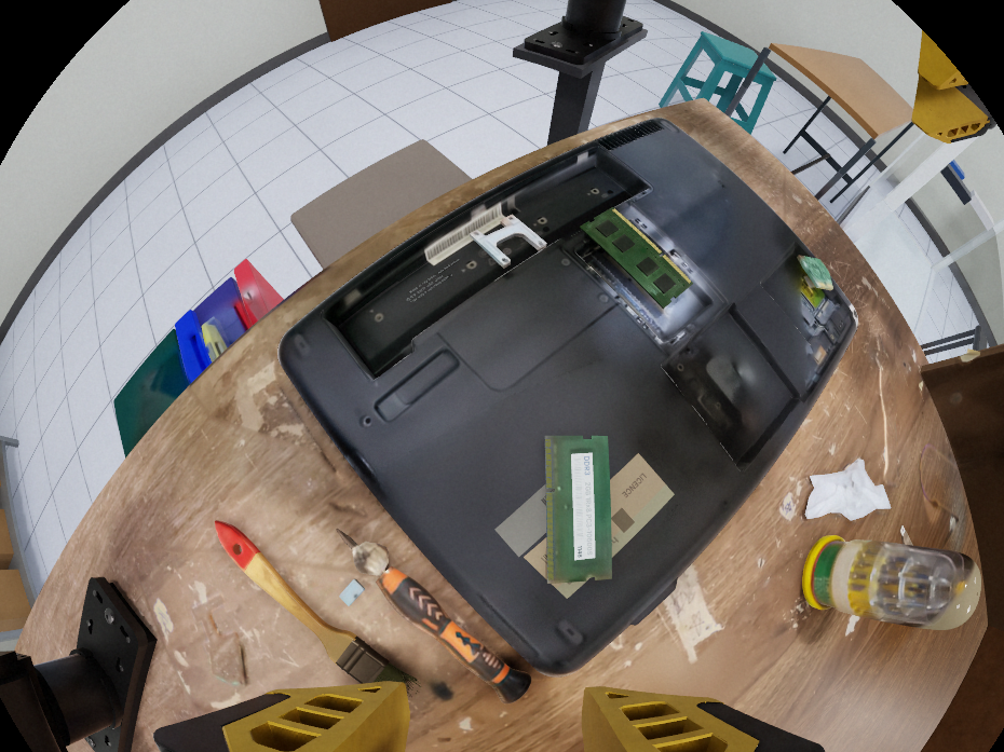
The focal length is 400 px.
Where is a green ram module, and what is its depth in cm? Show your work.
Location: (573, 504)
Edges: (577, 436), (579, 581)
Span in pixels = √((579 − 577)² + (581 − 436)²) = 145 px
Actual span ≈ 6.8 cm
Distance from the camera = focal length × actual span ÷ span in pixels = 400 × 6.8 ÷ 145 = 18.8 cm
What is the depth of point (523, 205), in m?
0.23
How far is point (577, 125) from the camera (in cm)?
41.7
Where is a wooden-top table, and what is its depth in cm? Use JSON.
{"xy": [738, 96], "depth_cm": 64.7}
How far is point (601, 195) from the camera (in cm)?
23.3
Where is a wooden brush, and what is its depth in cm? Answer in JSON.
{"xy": [362, 666], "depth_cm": 18.0}
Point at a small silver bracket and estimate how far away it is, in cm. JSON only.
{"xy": [501, 235], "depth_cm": 21.8}
